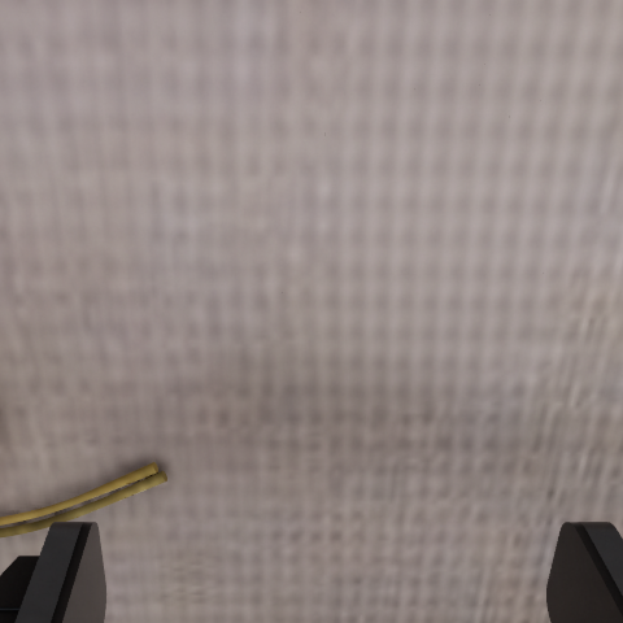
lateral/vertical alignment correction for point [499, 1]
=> 2.1 in right, then 3.2 in up
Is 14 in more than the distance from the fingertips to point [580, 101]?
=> Yes
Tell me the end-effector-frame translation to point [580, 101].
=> 3.2 in right, then 2.1 in up, then 4.7 in forward
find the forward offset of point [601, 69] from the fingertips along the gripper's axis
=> 4.7 in
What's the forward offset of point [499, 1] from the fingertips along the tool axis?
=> 4.7 in
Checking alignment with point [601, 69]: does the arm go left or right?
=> Right
